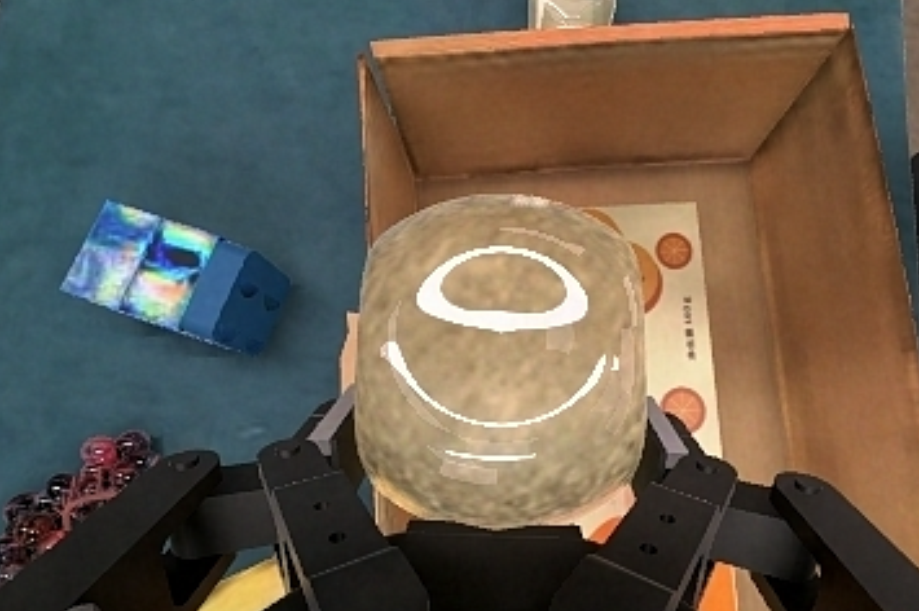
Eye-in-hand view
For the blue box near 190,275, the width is 61 mm.
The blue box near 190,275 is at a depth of 292 mm.
